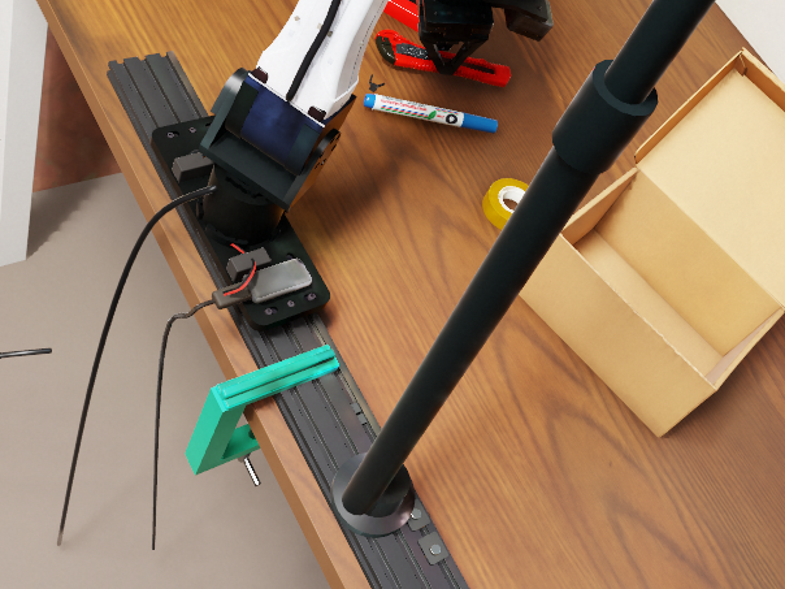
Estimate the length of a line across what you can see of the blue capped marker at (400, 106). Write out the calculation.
Physical size ≈ 10.2 cm
Endpoints: (364, 99), (462, 119)
Size in pixels = √((462 - 364)² + (119 - 99)²) = 100 px
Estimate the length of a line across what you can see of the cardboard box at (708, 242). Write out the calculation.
Physical size ≈ 19.4 cm
Endpoints: (633, 167), (781, 315)
Size in pixels = √((781 - 633)² + (315 - 167)²) = 209 px
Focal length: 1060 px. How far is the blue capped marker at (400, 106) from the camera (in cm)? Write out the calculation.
Depth = focal length · physical size / size in pixels = 1060 · 10.2 / 100 = 108.1 cm
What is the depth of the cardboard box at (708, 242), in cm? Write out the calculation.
Depth = focal length · physical size / size in pixels = 1060 · 19.4 / 209 = 98.4 cm
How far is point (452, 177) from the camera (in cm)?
104.0
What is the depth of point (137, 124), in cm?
92.4
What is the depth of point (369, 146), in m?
1.022
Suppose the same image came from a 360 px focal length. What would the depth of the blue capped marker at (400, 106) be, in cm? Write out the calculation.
Depth = focal length · physical size / size in pixels = 360 · 10.2 / 100 = 36.7 cm
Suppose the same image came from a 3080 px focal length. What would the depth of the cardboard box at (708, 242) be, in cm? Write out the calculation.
Depth = focal length · physical size / size in pixels = 3080 · 19.4 / 209 = 285.9 cm
